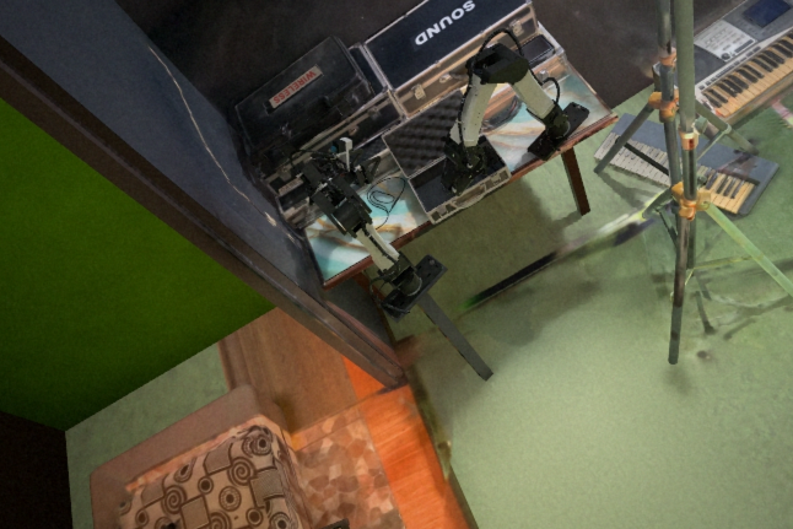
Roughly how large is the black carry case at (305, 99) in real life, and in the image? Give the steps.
True size ≈ 41.2 cm
Endpoints: (244, 144), (357, 63)
Size in pixels = √((357 − 244)² + (144 − 63)²) = 139 px
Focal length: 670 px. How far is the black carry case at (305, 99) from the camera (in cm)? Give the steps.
Depth = focal length × true size ÷ size in pixels = 670 × 41.2 ÷ 139 = 198.6 cm
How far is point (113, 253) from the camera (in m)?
2.470
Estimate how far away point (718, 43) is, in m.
2.589
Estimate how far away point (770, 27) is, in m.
2.559
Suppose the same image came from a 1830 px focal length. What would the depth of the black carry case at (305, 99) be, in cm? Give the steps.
Depth = focal length × true size ÷ size in pixels = 1830 × 41.2 ÷ 139 = 542.4 cm
